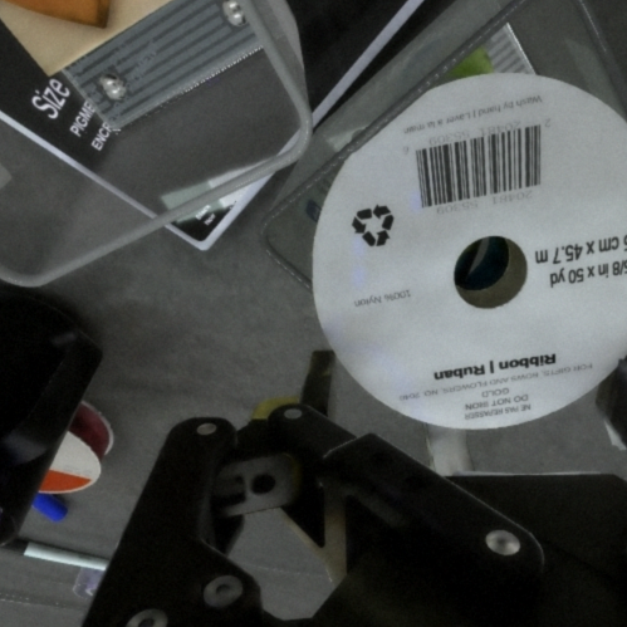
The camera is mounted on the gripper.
Which one is closer up, the black cup @ column 8, row 424 or the white disc @ column 432, row 329?
the white disc
Which one is closer up, the spot at pixel column 525, row 240 or the spot at pixel column 297, row 9?
the spot at pixel column 525, row 240
Which one is closer up, the spot at pixel column 545, row 608 or the spot at pixel column 282, row 410?
the spot at pixel column 545, row 608
Which one is closer up, the spot at pixel column 275, row 382 or the spot at pixel column 248, row 221?
the spot at pixel column 248, row 221
Tell me how far into the scene the spot at pixel column 424, row 135 sits, measured from the camera. Round it.
0.13 m
